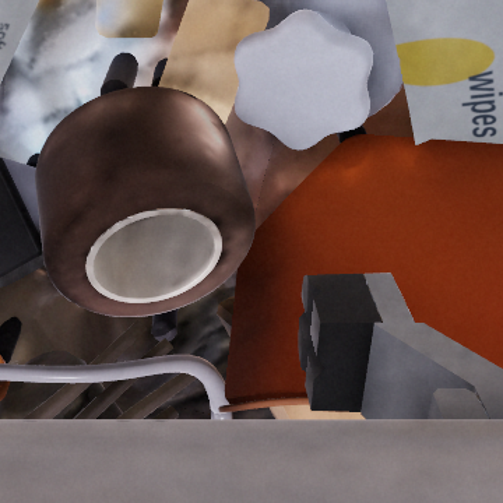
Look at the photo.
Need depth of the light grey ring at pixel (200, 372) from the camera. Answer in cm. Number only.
19.5
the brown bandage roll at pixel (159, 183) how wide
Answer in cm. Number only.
4.5
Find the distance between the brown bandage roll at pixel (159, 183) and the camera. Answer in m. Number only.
0.152
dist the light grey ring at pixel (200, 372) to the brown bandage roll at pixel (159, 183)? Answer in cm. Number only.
6.3
